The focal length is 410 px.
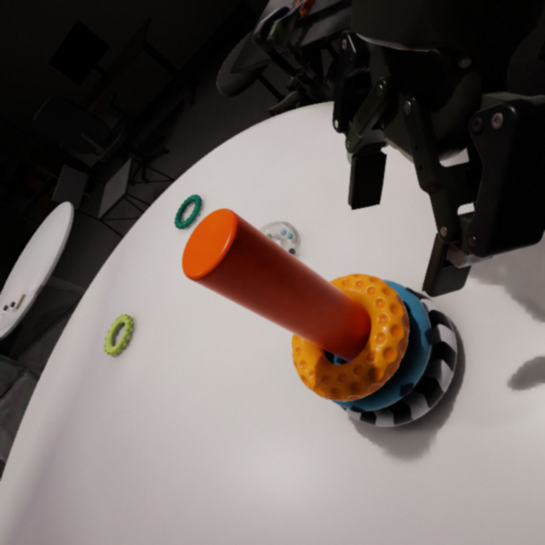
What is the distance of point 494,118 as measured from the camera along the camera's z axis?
14.3cm

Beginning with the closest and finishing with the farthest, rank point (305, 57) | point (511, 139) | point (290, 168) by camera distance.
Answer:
point (511, 139) → point (290, 168) → point (305, 57)

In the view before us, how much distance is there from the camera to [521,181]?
0.487 ft

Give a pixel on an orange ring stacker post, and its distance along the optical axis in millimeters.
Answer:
[249,263], 201 millimeters

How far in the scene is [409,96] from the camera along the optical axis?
0.18 metres

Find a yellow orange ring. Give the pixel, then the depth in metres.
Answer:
[358,371], 0.253 metres

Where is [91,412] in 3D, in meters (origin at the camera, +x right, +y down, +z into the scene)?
(-0.271, 0.210, 0.620)

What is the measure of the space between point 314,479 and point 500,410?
148 mm

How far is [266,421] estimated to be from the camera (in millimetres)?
382

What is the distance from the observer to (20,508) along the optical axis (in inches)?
25.19

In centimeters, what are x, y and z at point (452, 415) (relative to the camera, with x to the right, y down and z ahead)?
(12.0, 9.6, 27.6)

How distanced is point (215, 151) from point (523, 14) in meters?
0.63

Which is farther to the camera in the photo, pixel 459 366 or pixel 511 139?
pixel 459 366

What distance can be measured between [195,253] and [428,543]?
0.23m

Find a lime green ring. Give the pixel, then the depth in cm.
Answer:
[124,337], 63.0 cm

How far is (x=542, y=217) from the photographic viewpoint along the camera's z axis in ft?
0.53

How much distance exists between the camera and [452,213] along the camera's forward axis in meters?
0.18

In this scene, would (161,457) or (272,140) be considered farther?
(272,140)

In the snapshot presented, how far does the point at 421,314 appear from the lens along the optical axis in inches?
10.77

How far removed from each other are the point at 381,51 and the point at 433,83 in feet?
0.15

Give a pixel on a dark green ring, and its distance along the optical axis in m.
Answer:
(182, 209), 0.702 m
